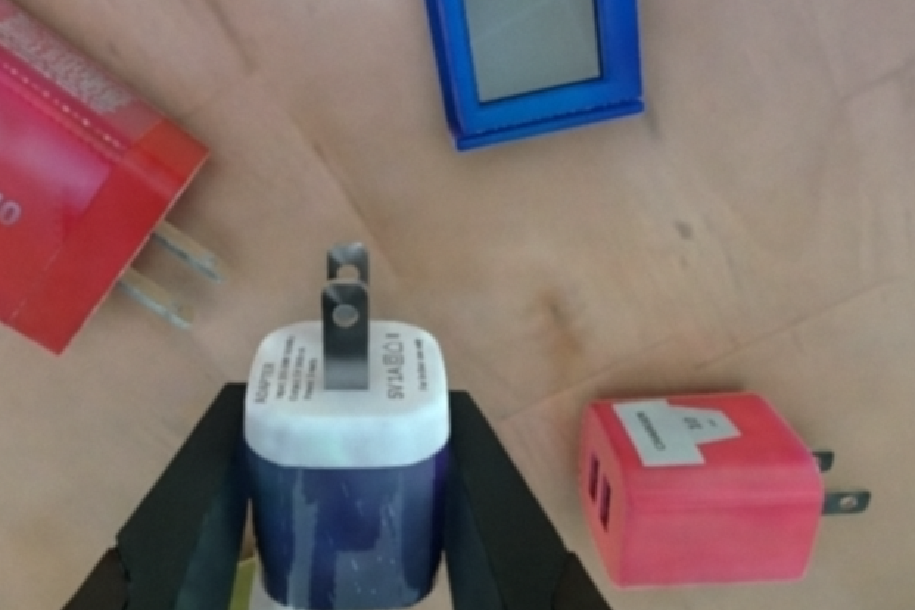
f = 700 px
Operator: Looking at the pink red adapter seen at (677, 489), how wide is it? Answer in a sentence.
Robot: Side to side, the width of the pink red adapter seen at (677, 489) is about 5.0 centimetres.
